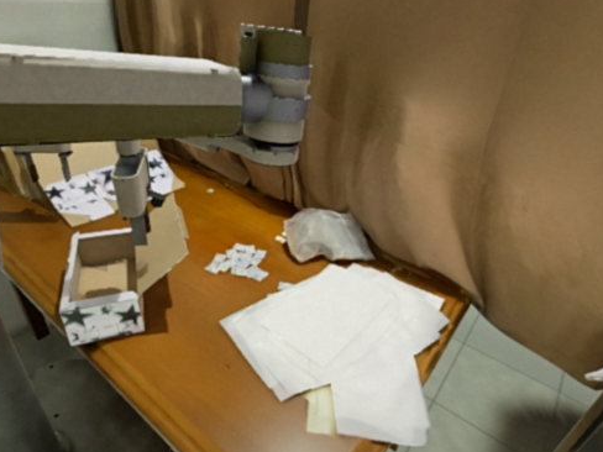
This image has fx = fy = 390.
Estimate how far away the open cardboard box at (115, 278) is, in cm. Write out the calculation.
Actual size ≈ 27.1 cm
Edge pixels: (60, 302), (187, 249)
Size in pixels = √((187 - 60)² + (302 - 249)²) = 138 px
Distance from the camera = focal length · actual size / size in pixels = 390 · 27.1 / 138 = 76.6 cm
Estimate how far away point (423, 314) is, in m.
0.92
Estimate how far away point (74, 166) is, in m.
1.33
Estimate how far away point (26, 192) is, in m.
1.31
